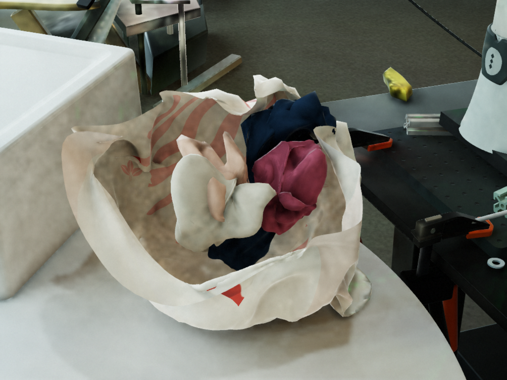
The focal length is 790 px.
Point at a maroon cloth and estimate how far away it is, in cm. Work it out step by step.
Position in the image: (282, 168)
Opposite edges: (284, 141), (298, 220)
Apparent span = √((298 − 284)² + (220 − 141)²) = 80 px
Real span ≈ 8.4 cm
Depth = focal length × real span ÷ apparent span = 790 × 8.4 ÷ 80 = 83.0 cm
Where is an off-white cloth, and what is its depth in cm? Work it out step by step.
Position in the image: (186, 199)
Opposite edges: (195, 252), (226, 179)
Apparent span = √((226 − 195)² + (252 − 179)²) = 79 px
Real span ≈ 7.9 cm
Depth = focal length × real span ÷ apparent span = 790 × 7.9 ÷ 79 = 79.0 cm
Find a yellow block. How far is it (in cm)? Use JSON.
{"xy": [396, 90], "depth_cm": 124.1}
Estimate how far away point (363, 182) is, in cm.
102.3
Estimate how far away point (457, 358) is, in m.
1.597
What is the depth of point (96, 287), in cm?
87.3
